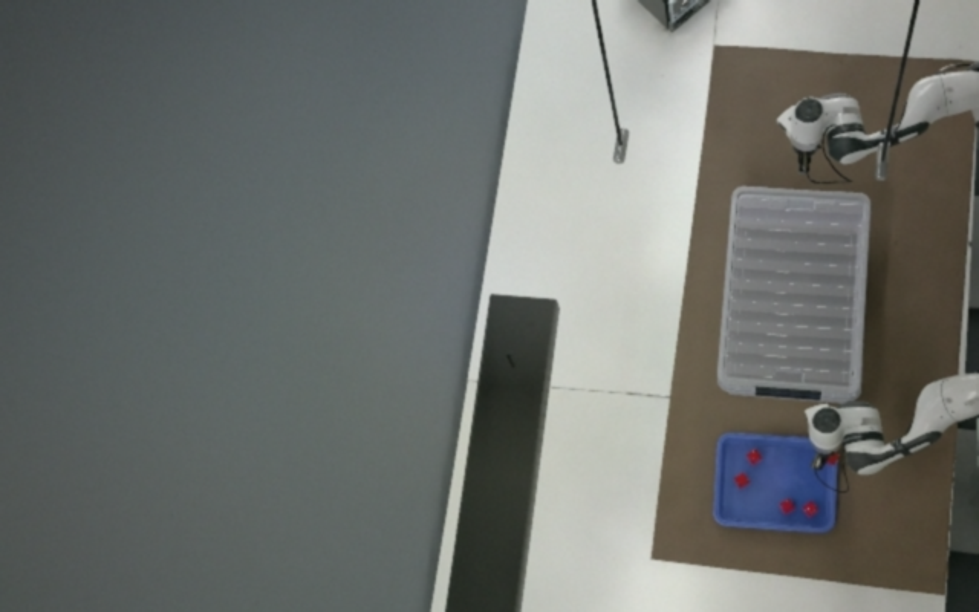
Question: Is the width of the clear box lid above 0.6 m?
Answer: No

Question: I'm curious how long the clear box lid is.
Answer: Around 0.58 m

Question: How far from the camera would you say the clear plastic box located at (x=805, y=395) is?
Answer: Around 4.19 m

